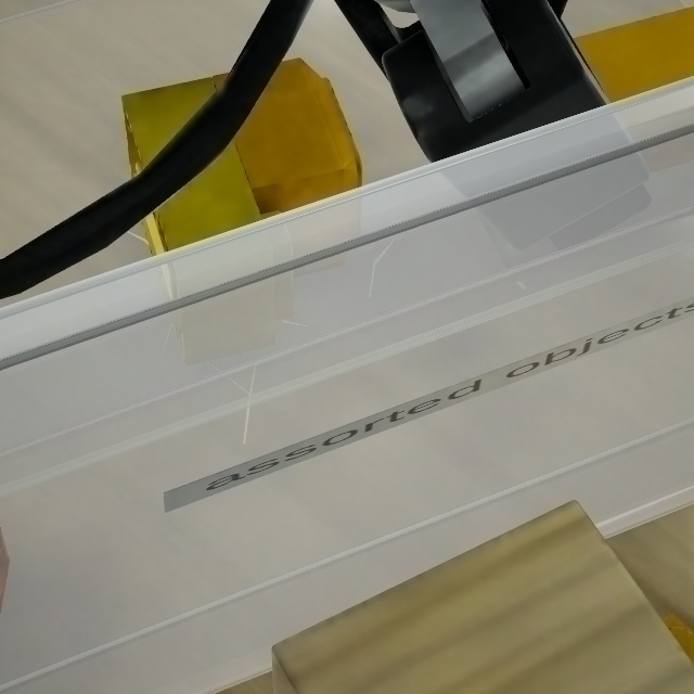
<question>camera distance: the surface at (495, 654) less than the surface at (182, 206)?</question>
<answer>Yes</answer>
<question>camera distance: the surface at (242, 61) less than the surface at (548, 574)?</question>
<answer>Yes</answer>
<question>camera distance: the surface at (557, 15) less than the surface at (535, 657)?</question>
<answer>No</answer>
<question>How far off is the surface at (264, 171) from whoever took this picture? In centimeters, please. Roughly is fine.</question>
<answer>Approx. 37 cm</answer>
<question>For the log: distance between the surface at (495, 654) and the surface at (242, 61)? In centimeters, please. Roughly is fine.</question>
<answer>Approx. 10 cm</answer>
